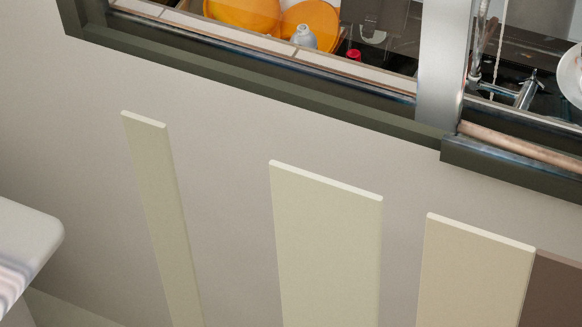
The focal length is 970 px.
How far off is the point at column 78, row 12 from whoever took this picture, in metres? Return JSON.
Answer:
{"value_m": 1.88}
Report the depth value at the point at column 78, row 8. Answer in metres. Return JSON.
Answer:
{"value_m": 1.88}
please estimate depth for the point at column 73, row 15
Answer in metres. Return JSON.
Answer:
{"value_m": 1.89}
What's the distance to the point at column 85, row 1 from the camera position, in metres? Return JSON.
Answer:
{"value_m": 1.88}
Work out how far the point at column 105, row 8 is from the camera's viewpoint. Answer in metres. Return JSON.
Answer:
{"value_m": 1.88}
